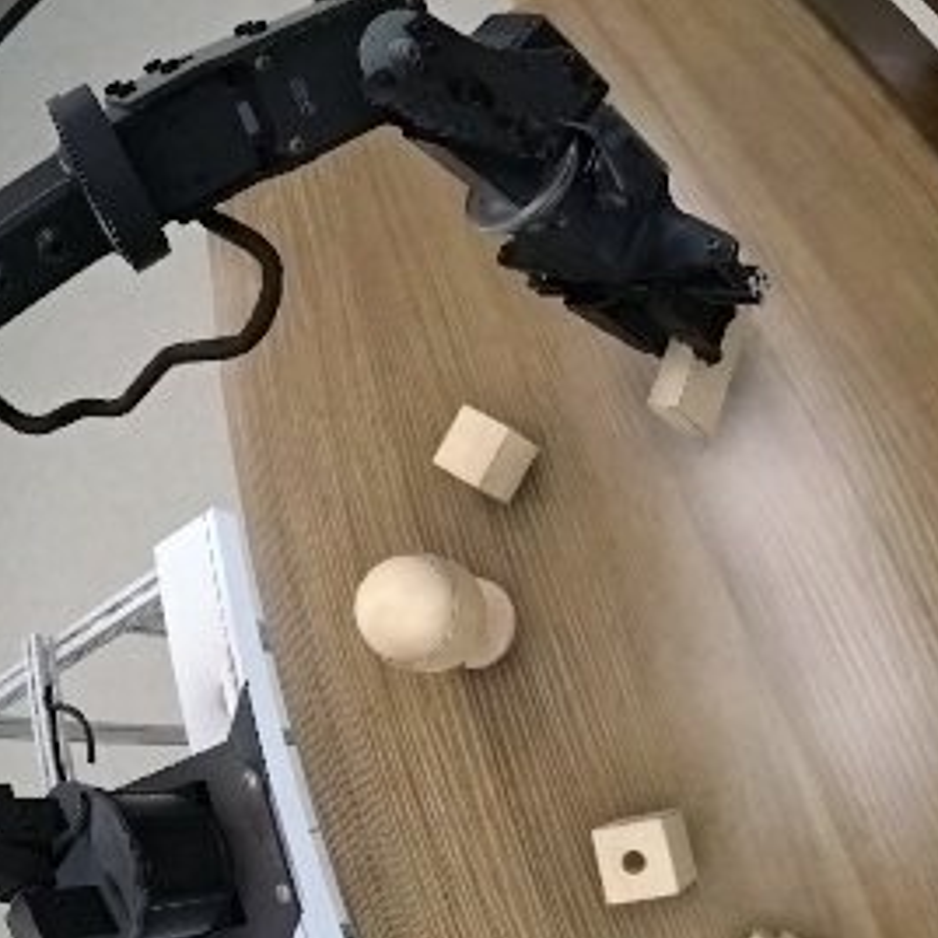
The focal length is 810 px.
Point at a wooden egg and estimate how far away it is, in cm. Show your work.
Pixel: (400, 596)
Edge pixels: (404, 556), (404, 660)
Size in pixels = 660 − 556 = 104 px
Real size ≈ 4.0 cm
Distance from the camera = focal length × real size ÷ size in pixels = 810 × 4.0 ÷ 104 = 31.2 cm
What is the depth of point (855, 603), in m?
0.306
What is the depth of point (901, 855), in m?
0.275
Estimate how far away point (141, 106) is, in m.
0.142
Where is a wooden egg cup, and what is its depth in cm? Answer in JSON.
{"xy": [470, 596], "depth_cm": 31.3}
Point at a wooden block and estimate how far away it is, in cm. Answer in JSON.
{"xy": [645, 848], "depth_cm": 28.2}
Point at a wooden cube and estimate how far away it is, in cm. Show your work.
Pixel: (484, 442)
Edge pixels: (448, 433), (524, 475)
Size in pixels = √((524 − 448)² + (475 − 433)²) = 87 px
Real size ≈ 4.0 cm
Distance from the camera = focal length × real size ÷ size in pixels = 810 × 4.0 ÷ 87 = 37.2 cm
